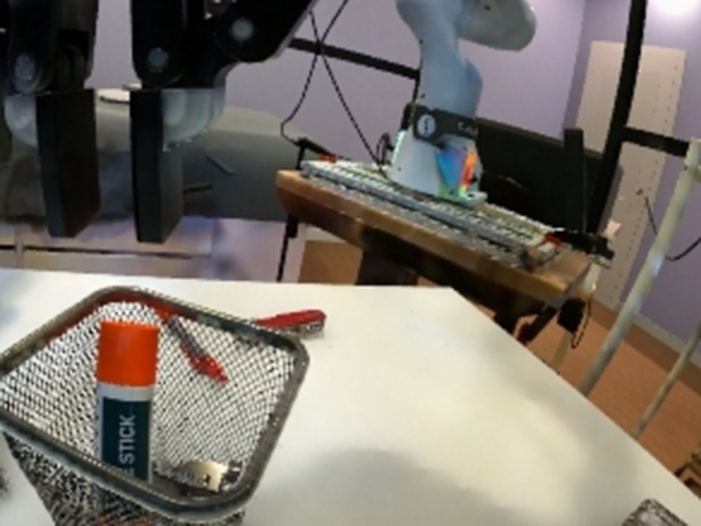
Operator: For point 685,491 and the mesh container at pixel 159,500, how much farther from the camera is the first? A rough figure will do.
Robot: 18 cm.
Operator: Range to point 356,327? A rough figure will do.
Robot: Looks like 43 cm.
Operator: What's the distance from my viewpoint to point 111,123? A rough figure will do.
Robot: Depth: 137 cm.
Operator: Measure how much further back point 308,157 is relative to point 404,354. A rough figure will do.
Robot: About 132 cm further away.
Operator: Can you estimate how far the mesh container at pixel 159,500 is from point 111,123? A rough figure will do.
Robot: Around 162 cm.
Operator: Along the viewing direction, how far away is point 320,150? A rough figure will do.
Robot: The camera is 92 cm from point 320,150.
